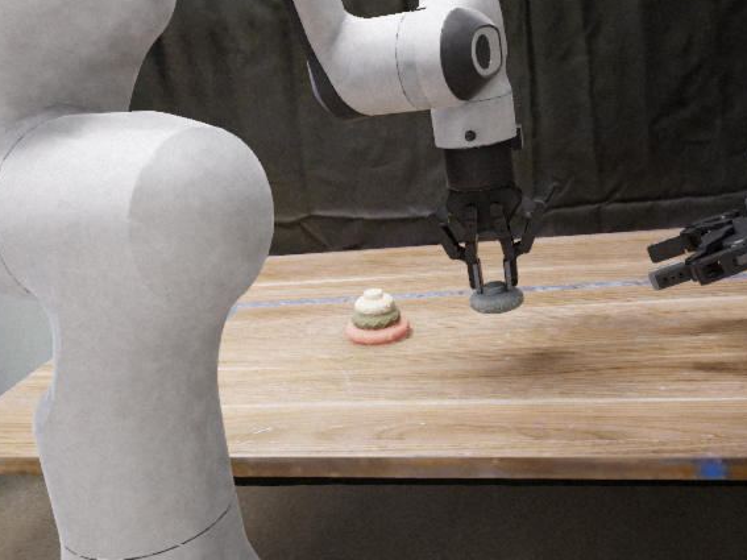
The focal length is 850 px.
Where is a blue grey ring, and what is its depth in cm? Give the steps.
Position in the image: (492, 301)
Edge pixels: (470, 297), (524, 297)
Size in pixels = 524 - 470 = 54 px
Actual size ≈ 5.9 cm
Distance from the camera = focal length × actual size / size in pixels = 850 × 5.9 / 54 = 92.9 cm
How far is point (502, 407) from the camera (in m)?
0.898
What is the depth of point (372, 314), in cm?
111.3
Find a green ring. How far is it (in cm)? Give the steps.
Position in the image: (370, 324)
Edge pixels: (351, 322), (400, 316)
Size in pixels = √((400 - 351)² + (322 - 316)²) = 49 px
Actual size ≈ 6.5 cm
Distance from the camera = focal length × actual size / size in pixels = 850 × 6.5 / 49 = 112.8 cm
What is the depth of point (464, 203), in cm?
93.6
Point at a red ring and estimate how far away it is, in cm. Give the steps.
Position in the image: (405, 324)
Edge pixels: (348, 336), (409, 327)
Size in pixels = √((409 - 348)² + (336 - 327)²) = 62 px
Actual size ≈ 8.3 cm
Distance from the camera = focal length × actual size / size in pixels = 850 × 8.3 / 62 = 113.8 cm
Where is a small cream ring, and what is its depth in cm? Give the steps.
Position in the image: (377, 299)
Edge pixels: (355, 302), (394, 302)
Size in pixels = 394 - 355 = 39 px
Actual size ≈ 5.2 cm
Distance from the camera = focal length × actual size / size in pixels = 850 × 5.2 / 39 = 113.3 cm
